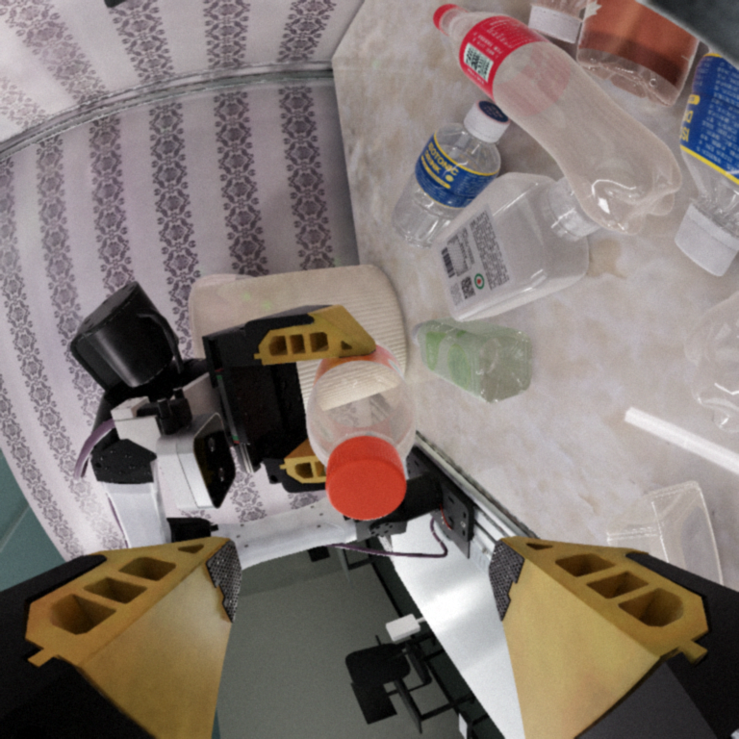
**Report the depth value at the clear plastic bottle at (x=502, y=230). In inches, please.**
8 inches

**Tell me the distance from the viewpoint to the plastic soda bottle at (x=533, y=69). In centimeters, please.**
13 centimeters

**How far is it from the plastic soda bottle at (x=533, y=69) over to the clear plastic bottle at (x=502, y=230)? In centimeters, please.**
11 centimeters

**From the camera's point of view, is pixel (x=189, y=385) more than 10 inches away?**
no

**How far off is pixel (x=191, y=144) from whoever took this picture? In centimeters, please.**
54 centimeters

